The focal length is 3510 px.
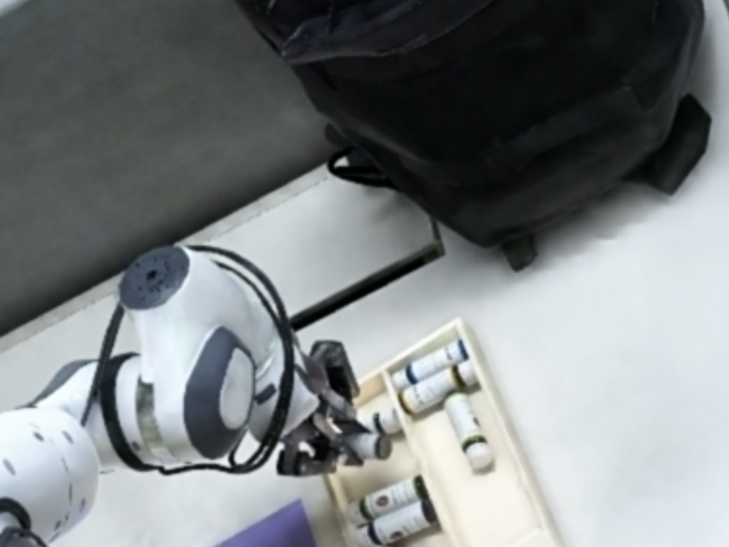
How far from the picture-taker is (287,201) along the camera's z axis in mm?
3477

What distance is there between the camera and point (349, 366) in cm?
319.1

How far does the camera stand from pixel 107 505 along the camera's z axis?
3.416 m

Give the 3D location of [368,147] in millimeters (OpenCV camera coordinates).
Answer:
(4, -120, 3343)

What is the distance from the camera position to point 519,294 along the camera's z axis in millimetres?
3281

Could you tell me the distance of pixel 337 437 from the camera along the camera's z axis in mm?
3177

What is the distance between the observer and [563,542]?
10.261 ft

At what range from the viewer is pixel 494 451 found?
3.211 m

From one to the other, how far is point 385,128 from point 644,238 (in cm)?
25.9

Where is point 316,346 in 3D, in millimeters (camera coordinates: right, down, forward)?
(-44, 67, 3183)

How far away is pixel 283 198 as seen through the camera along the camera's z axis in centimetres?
348.3

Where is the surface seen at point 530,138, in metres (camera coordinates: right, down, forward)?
(0.152, -0.124, 3.210)

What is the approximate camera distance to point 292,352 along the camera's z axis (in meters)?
3.008

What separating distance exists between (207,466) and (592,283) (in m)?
0.422
